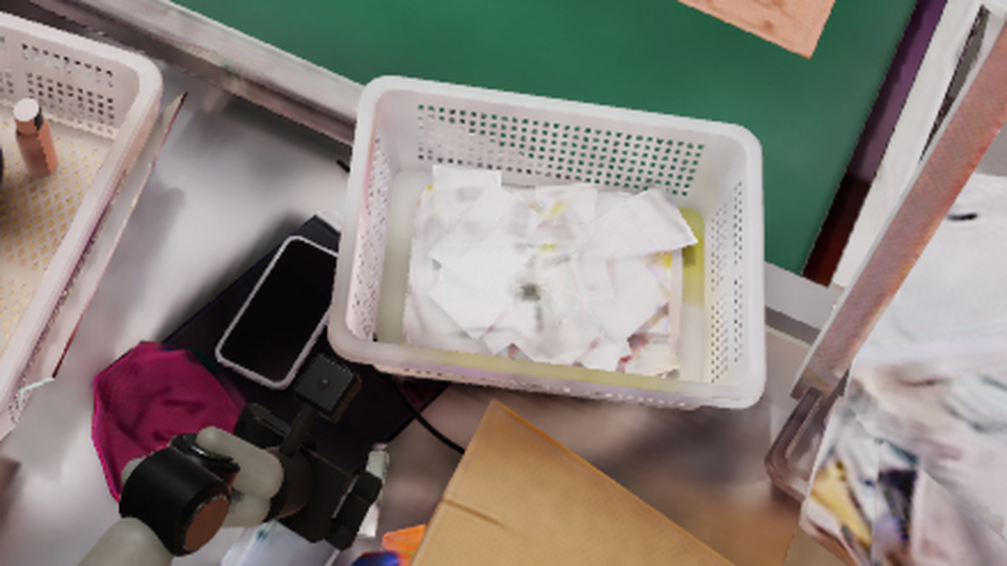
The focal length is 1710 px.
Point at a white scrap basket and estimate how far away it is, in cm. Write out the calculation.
Location: (715, 175)
Endpoints: (343, 217), (764, 277)
Apparent size = sqrt((764 - 343)^2 + (277 - 217)^2) = 425 px
Physical size ≈ 40.2 cm
Depth = focal length * physical size / apparent size = 1710 * 40.2 / 425 = 161.7 cm
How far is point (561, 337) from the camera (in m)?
1.647
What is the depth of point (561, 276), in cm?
167.5
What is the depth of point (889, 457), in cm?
158.8
